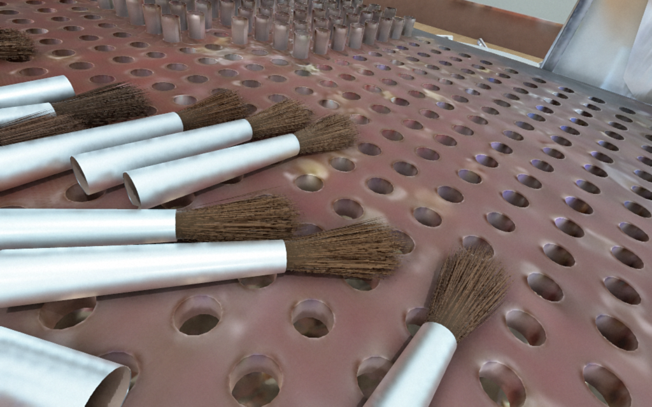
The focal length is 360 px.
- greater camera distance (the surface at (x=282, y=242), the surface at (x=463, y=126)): The surface at (x=463, y=126).
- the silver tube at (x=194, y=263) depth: 5.8cm.
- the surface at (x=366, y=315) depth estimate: 6.3cm.
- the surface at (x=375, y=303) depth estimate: 6.5cm.
